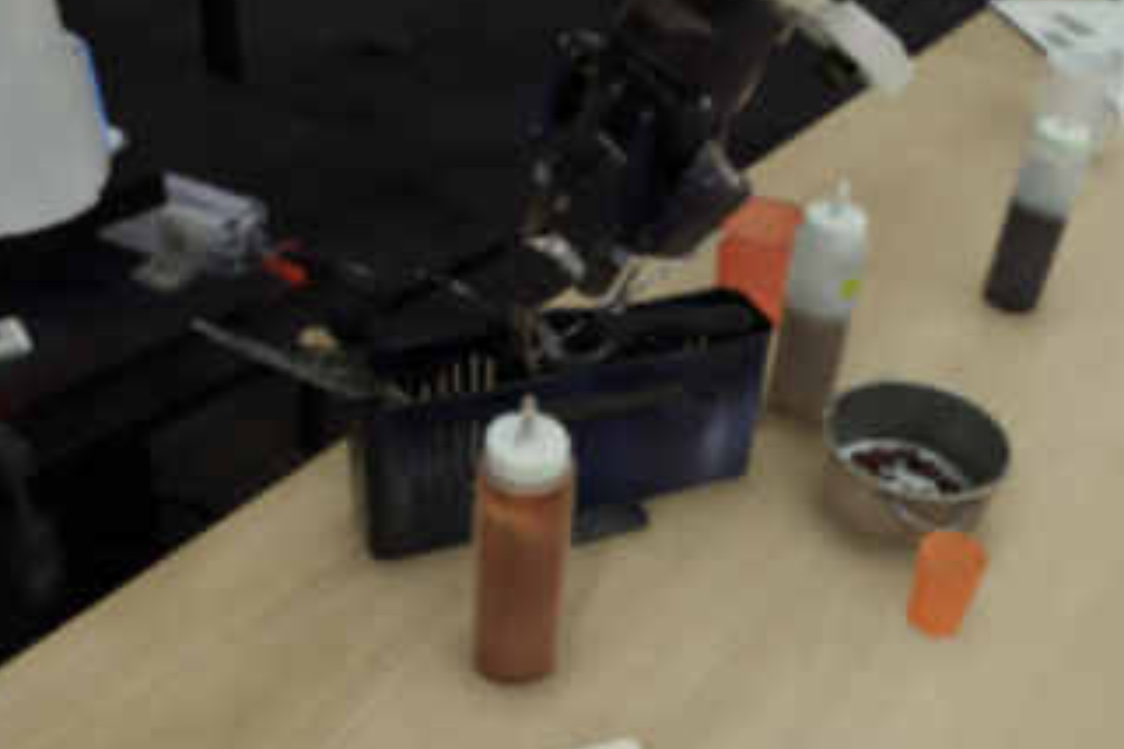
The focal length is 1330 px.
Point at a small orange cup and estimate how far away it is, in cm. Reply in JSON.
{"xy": [947, 551], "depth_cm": 78.5}
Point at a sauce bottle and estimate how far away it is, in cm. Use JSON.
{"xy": [824, 267], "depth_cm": 85.1}
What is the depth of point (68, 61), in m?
0.84
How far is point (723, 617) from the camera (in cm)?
77.2
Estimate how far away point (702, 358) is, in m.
0.79
